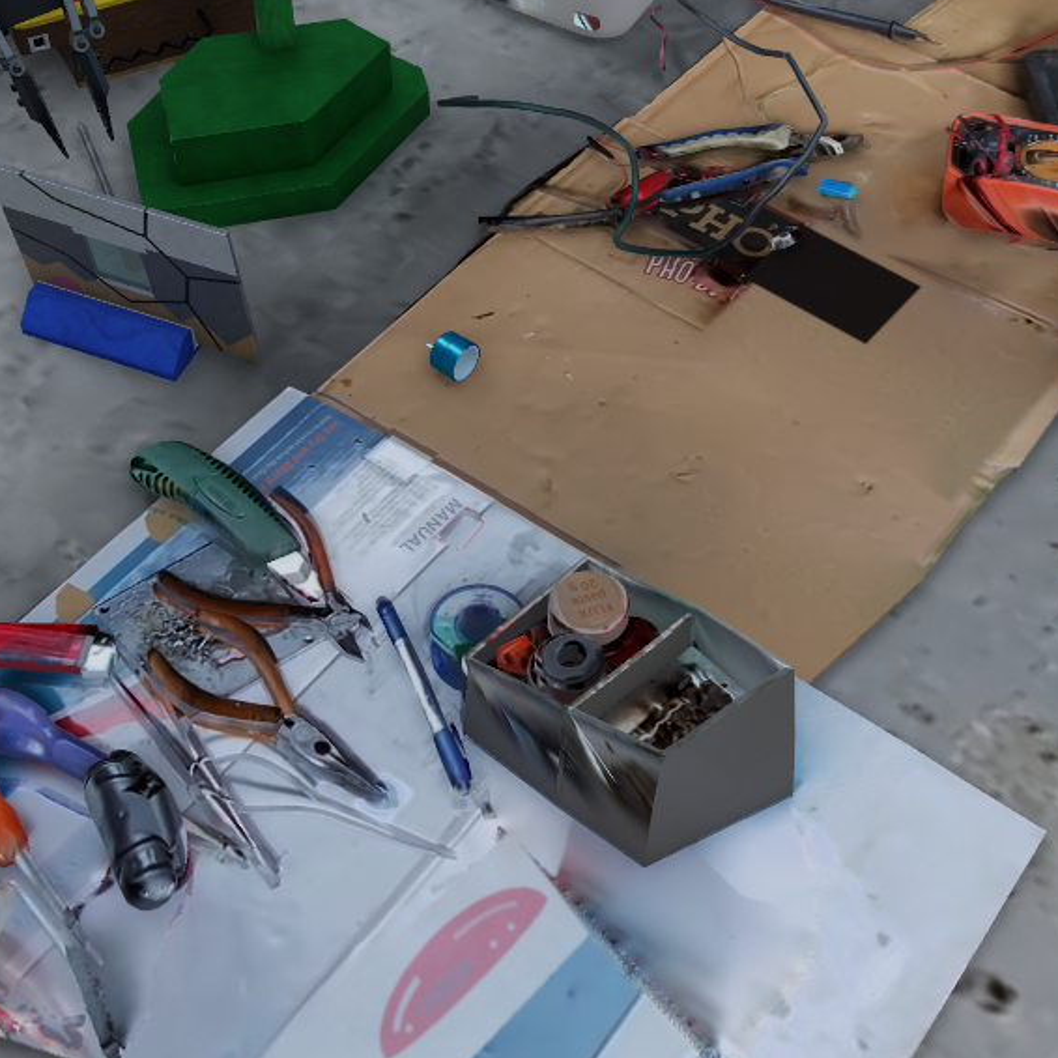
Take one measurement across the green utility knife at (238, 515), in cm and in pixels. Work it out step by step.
Real size ≈ 3.5 cm
Edge pixels: (224, 536), (257, 488)
Apparent size = √((257 - 224)² + (536 - 488)²) = 58 px
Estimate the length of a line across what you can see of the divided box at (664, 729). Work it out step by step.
Real size ≈ 16.7 cm
Edge pixels: (508, 620), (772, 805)
Apparent size = √((772 - 508)² + (805 - 620)²) = 322 px
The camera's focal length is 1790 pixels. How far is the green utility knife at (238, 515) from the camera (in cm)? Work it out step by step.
Distance from the camera = focal length · real size / apparent size = 1790 · 3.5 / 58 = 108.0 cm
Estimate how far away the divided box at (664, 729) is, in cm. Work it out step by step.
Distance from the camera = focal length · real size / apparent size = 1790 · 16.7 / 322 = 92.8 cm
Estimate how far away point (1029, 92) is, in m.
1.336
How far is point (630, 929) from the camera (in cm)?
89.3
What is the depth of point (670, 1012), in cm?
86.8
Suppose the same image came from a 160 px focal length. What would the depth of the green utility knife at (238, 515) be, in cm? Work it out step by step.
Distance from the camera = focal length · real size / apparent size = 160 · 3.5 / 58 = 9.7 cm
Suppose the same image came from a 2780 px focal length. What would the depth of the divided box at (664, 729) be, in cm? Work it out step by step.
Distance from the camera = focal length · real size / apparent size = 2780 · 16.7 / 322 = 144.2 cm
